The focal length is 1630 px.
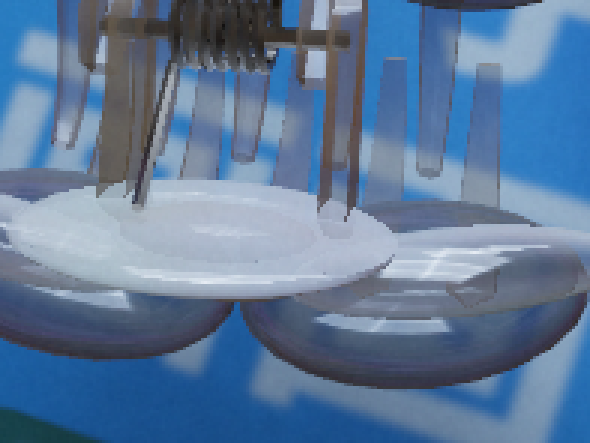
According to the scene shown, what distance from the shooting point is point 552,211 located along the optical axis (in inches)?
5.09

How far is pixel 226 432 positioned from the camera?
0.427ft

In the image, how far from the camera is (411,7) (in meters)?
0.133

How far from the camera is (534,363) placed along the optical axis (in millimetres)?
128

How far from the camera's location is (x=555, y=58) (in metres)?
0.131

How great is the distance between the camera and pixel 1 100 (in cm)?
13.6

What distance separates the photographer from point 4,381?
0.436 feet

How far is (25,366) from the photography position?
5.23 inches
